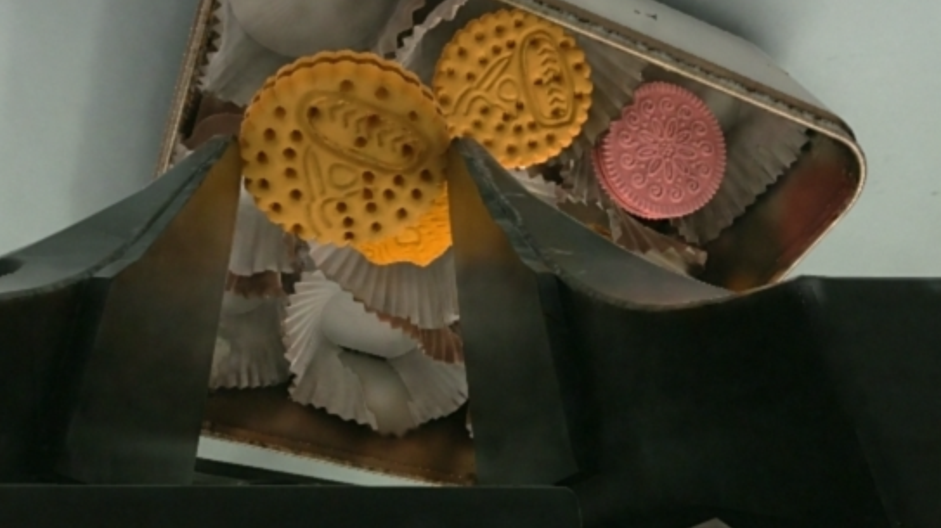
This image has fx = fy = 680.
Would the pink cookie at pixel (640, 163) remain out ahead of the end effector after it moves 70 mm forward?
no

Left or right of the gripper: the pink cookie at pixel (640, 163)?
right

